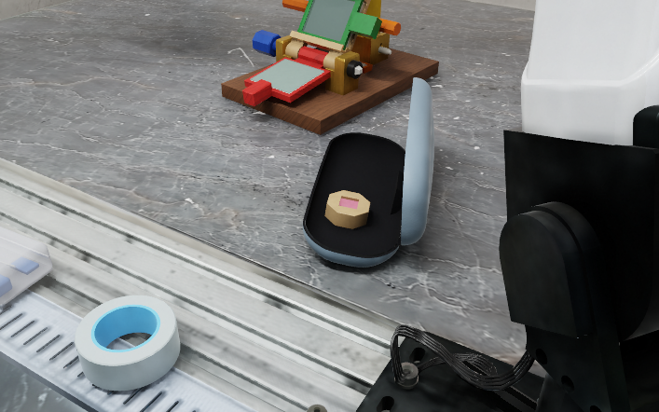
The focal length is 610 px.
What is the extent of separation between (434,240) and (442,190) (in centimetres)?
6.7

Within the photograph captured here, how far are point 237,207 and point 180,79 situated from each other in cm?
26.8

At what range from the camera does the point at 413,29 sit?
83.0 cm

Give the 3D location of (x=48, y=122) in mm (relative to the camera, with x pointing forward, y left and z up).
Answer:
(573, 264, 78)

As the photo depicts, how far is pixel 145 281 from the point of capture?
394 mm

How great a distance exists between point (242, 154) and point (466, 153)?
194 mm

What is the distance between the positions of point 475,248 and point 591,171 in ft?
0.796

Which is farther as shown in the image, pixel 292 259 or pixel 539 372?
pixel 292 259

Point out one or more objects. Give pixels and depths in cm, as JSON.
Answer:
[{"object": "tape roll", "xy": [147, 312], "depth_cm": 33.2}, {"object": "tan octagonal block", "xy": [357, 206], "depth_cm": 43.5}, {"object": "open glasses case", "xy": [400, 192], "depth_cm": 43.7}, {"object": "mirror", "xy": [294, 75], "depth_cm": 58.9}]

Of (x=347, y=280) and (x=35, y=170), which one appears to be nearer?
(x=347, y=280)

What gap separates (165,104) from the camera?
61.1cm

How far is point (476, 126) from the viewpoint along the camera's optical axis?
582mm

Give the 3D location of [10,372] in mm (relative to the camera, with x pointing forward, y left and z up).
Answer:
(317, 166, -87)

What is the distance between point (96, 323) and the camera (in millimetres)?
320

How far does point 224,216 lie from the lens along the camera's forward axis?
44.7 centimetres

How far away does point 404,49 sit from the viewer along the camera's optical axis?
76.0 cm

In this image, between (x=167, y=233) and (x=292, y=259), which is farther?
(x=167, y=233)

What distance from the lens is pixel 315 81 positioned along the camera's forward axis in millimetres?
580
